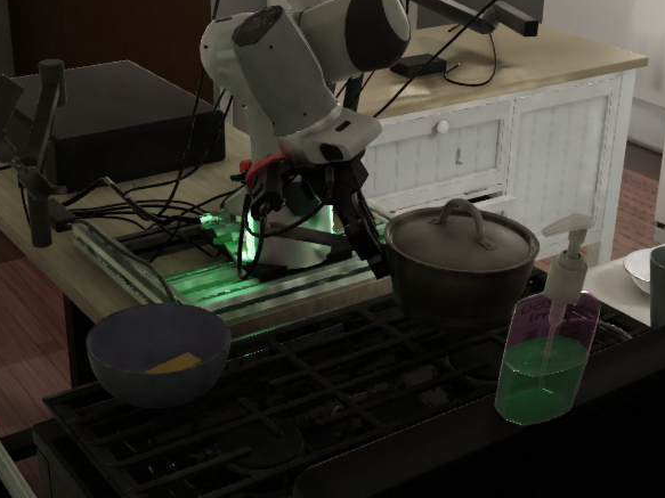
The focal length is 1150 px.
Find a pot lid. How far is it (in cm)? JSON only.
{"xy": [497, 241], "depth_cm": 142.7}
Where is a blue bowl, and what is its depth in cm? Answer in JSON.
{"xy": [204, 334], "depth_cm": 142.5}
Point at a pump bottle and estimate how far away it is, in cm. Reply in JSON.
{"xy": [540, 384], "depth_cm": 86.9}
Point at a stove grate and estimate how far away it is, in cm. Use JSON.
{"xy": [62, 403], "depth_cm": 134.3}
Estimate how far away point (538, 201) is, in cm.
294.9
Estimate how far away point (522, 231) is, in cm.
147.7
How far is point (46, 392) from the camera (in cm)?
311.1
